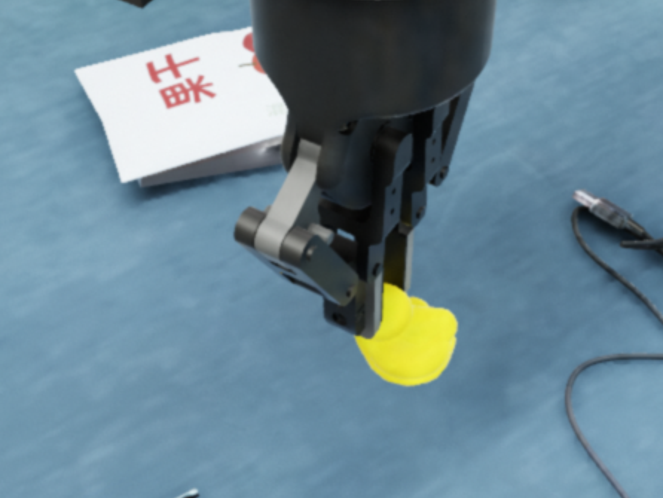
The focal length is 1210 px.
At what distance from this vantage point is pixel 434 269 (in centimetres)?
64.0

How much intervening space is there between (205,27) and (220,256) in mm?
203

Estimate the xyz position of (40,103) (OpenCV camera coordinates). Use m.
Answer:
(-0.176, -0.088, 0.736)

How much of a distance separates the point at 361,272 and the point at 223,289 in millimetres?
220

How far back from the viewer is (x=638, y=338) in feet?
1.99

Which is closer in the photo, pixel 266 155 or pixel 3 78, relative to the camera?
pixel 266 155

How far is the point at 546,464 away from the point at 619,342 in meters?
0.09

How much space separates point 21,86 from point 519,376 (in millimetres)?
361

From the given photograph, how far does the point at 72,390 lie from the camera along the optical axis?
0.59 meters

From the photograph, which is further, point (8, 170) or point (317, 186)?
point (8, 170)

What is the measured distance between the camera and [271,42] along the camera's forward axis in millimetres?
352

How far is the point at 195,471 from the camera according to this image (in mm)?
557

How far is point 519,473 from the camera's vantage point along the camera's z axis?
1.818 ft

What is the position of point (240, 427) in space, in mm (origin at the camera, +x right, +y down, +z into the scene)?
(-43, 85, 574)

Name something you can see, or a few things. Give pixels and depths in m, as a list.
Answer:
- yellow rubber duck [403,351]: 0.464 m
- black cable [608,208]: 0.648 m

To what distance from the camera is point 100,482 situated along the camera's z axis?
0.55 meters

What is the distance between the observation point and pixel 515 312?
0.62 metres

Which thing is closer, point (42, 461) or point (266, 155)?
point (42, 461)
